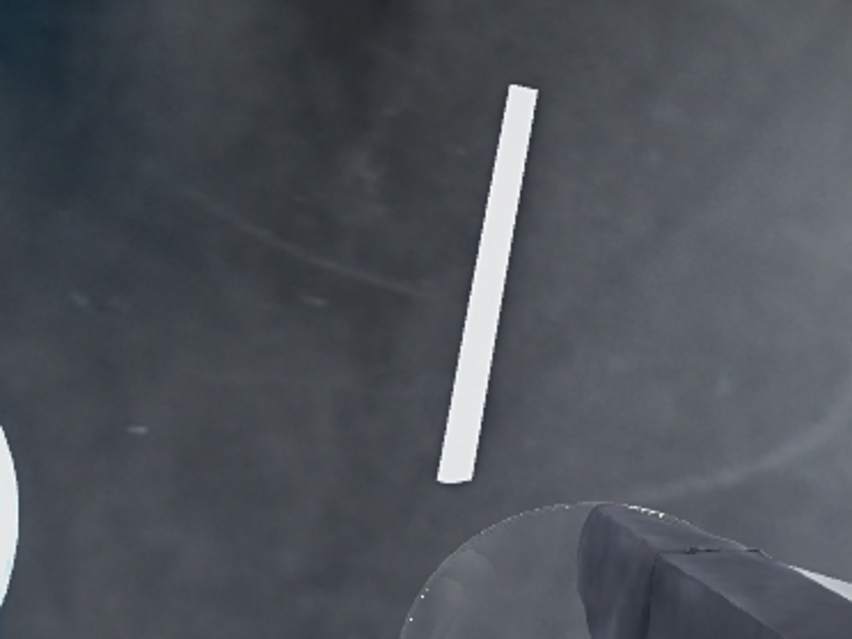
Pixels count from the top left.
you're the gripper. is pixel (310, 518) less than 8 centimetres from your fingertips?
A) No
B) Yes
A)
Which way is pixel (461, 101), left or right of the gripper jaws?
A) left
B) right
B)
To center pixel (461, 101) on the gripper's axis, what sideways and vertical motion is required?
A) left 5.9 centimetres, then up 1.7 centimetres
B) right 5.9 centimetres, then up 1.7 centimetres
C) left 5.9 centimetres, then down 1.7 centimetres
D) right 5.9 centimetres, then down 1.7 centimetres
D)
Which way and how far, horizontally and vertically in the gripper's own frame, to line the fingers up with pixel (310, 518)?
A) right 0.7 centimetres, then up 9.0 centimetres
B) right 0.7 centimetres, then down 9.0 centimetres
B)
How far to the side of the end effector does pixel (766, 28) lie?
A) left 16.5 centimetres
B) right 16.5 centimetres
B)
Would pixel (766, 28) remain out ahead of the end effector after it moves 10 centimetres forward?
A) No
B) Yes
B)
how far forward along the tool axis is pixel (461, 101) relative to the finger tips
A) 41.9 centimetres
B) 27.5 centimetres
B)
